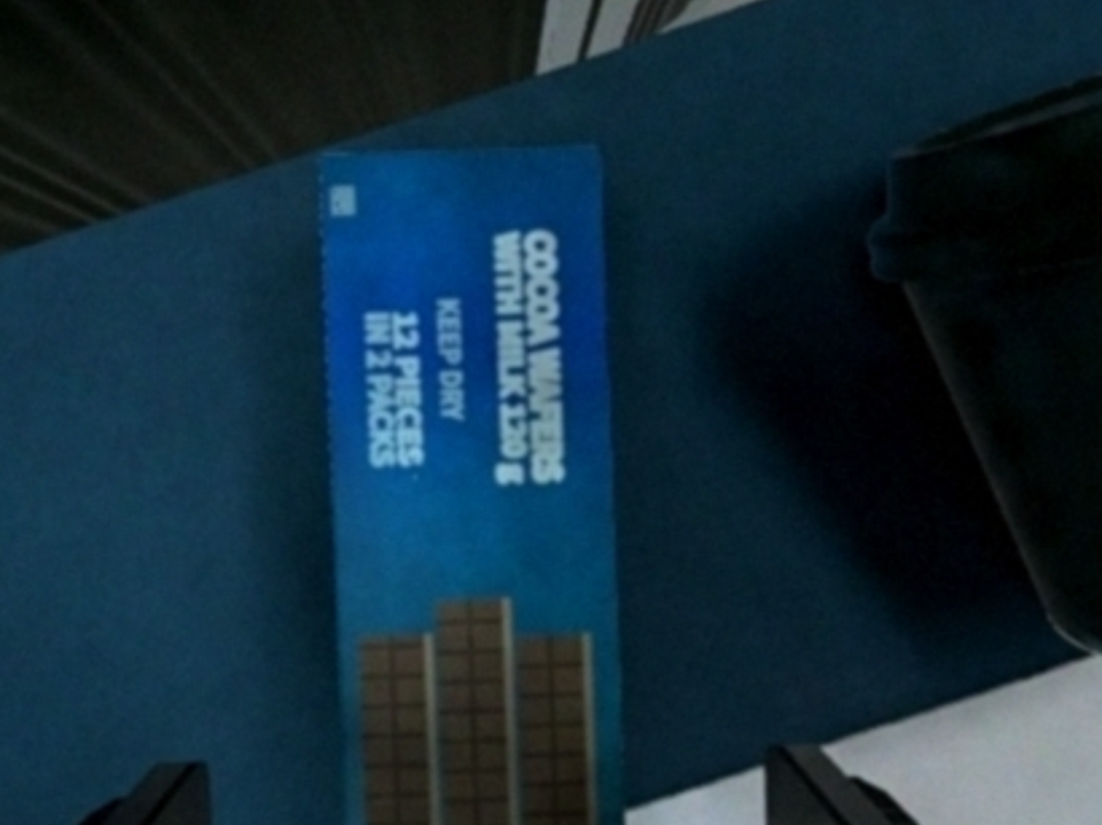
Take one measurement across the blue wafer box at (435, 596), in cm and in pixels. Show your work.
Actual span ≈ 5.1 cm
Edge pixels: (336, 600), (615, 590)
Span in the image = √((615 - 336)² + (600 - 590)²) = 279 px
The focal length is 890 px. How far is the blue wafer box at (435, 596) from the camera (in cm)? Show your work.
Distance = focal length · actual span / span in the image = 890 · 5.1 / 279 = 16.3 cm
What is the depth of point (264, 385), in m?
0.212
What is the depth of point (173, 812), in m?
0.121
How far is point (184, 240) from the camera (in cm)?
21.1
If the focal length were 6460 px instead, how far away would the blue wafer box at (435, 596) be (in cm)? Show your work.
Distance = focal length · actual span / span in the image = 6460 · 5.1 / 279 = 118.1 cm
